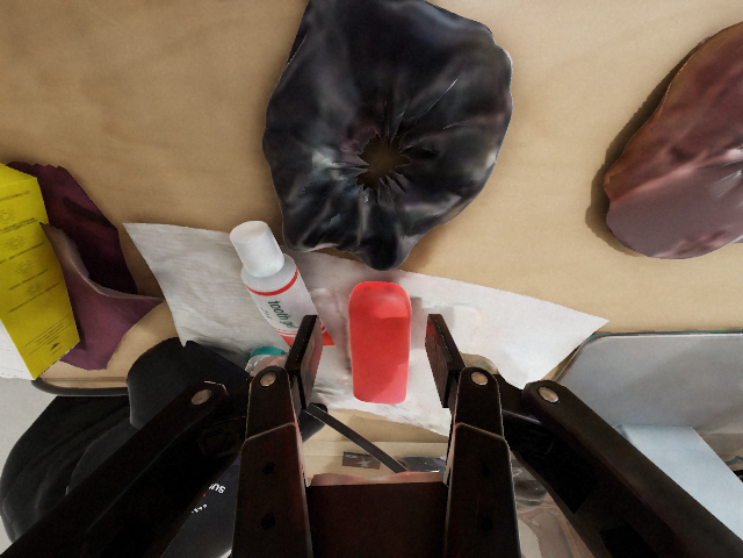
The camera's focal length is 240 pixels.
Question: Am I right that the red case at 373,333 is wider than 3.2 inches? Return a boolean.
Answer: false

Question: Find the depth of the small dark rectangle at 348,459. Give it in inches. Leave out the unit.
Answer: 11.3

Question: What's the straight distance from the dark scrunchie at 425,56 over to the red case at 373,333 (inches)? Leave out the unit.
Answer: 4.7

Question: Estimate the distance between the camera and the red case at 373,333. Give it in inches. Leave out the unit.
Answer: 5.5

